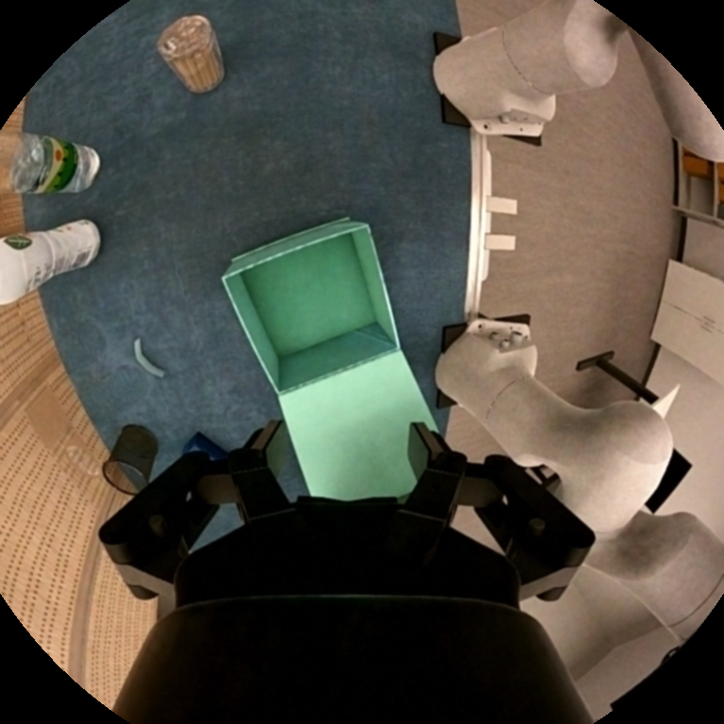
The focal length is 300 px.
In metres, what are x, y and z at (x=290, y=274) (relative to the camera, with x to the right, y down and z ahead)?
(-0.095, -0.117, 0.377)

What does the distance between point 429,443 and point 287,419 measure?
254mm

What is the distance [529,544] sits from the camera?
64 millimetres

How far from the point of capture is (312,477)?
1.044ft

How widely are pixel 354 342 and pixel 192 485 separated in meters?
0.334

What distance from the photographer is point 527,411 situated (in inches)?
13.34

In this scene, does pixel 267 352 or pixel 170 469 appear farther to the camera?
pixel 267 352

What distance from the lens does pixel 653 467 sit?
0.160 metres

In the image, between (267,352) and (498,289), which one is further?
(498,289)

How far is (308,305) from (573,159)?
180.1 centimetres

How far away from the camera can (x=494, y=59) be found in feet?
0.615

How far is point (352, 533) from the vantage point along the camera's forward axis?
6.8cm

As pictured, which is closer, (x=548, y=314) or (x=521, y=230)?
(x=521, y=230)

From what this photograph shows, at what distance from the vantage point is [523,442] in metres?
0.327

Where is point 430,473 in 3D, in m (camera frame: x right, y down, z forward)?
(0.022, 0.035, 0.088)

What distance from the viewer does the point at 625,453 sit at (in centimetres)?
18.0

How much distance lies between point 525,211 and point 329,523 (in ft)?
5.259
